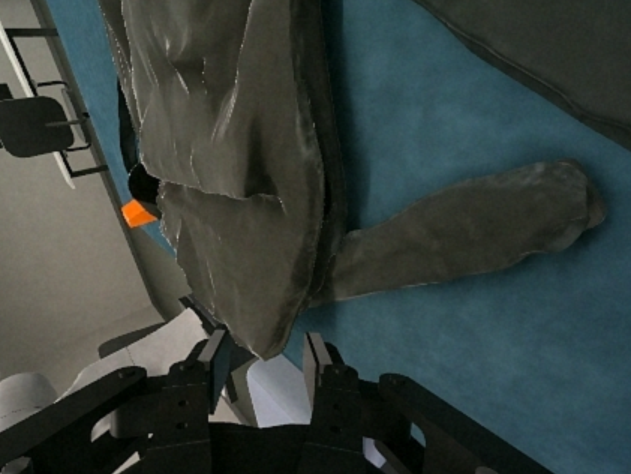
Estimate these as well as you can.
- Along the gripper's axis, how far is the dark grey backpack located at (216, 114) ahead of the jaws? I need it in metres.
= 0.084
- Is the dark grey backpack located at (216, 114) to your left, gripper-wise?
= Yes
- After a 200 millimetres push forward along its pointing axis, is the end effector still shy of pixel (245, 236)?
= No
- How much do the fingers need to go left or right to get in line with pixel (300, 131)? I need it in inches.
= right 0.7
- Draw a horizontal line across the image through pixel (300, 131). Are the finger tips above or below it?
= Below
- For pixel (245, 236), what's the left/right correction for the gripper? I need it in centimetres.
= left 2.0
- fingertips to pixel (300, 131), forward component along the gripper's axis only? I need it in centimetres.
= 2.4
